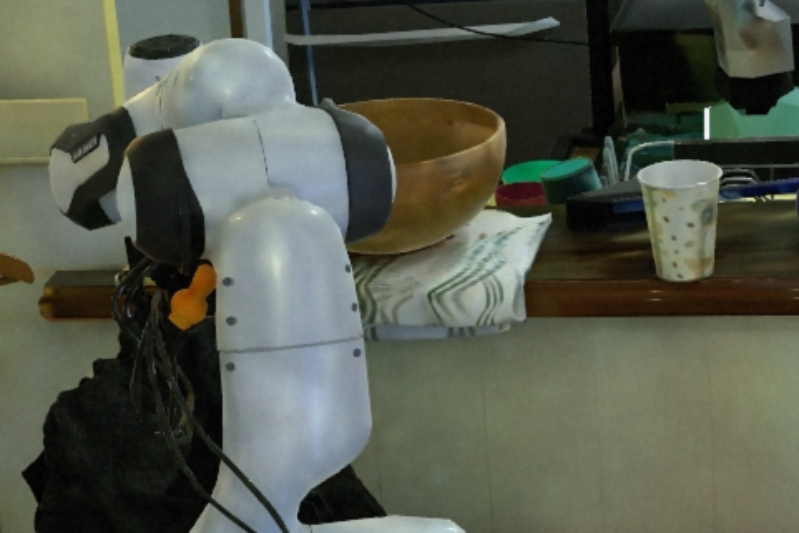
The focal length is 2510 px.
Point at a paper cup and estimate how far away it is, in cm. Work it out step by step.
Location: (691, 251)
Edge pixels: (679, 161), (679, 282)
Apparent size = 282 - 161 = 121 px
True size ≈ 13.3 cm
Depth = focal length · true size / apparent size = 2510 · 13.3 / 121 = 275.9 cm
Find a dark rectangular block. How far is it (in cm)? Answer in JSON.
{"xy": [612, 213], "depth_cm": 281.4}
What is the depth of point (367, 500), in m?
2.632
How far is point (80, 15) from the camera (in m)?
2.738
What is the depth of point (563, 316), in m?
2.693
